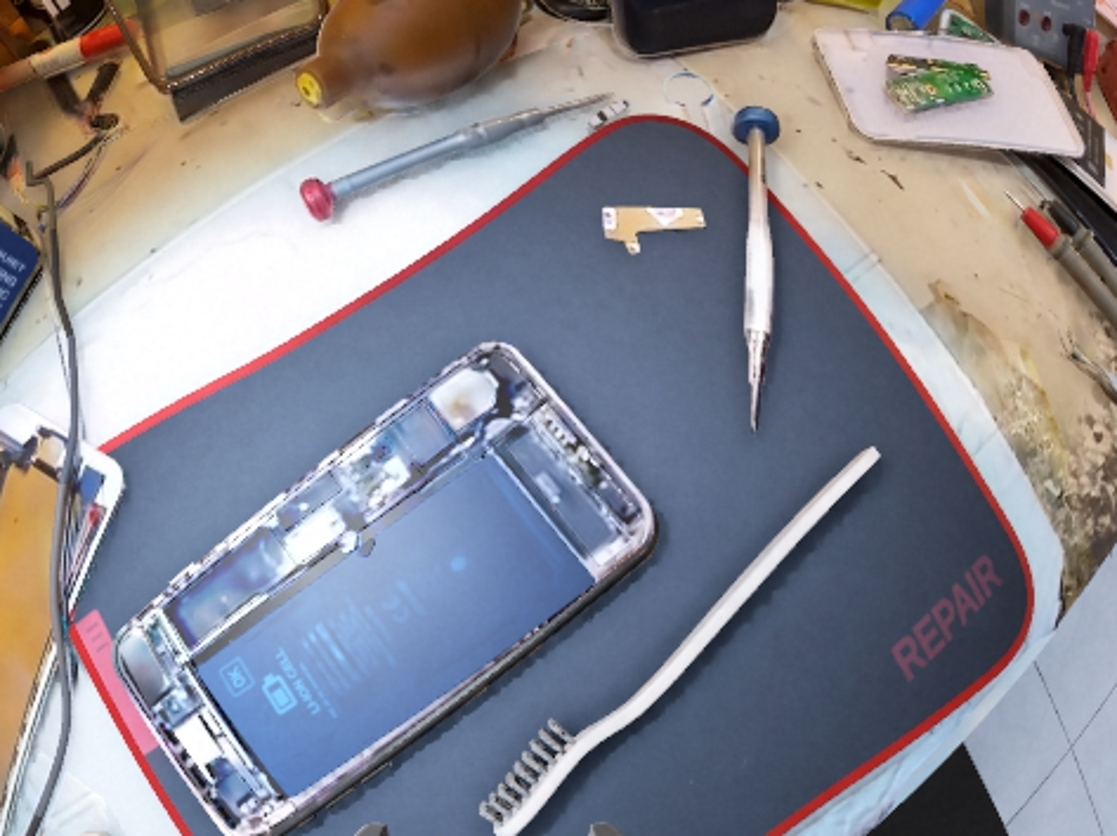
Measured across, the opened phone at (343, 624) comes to 7.8 cm.
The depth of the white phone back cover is 21.6 cm.
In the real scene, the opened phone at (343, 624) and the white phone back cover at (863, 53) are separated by 31.7 cm, point to point.
